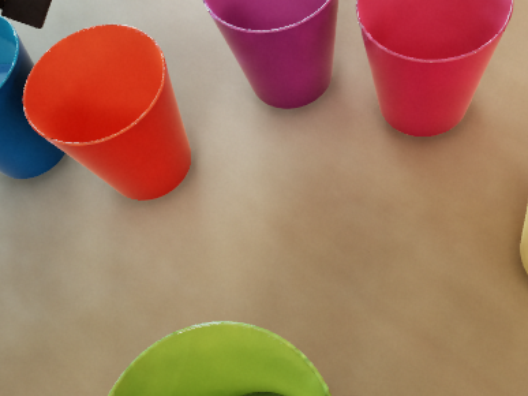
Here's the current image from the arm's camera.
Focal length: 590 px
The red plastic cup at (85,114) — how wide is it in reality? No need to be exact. 9 cm.
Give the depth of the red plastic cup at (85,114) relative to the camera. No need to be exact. 34 cm.
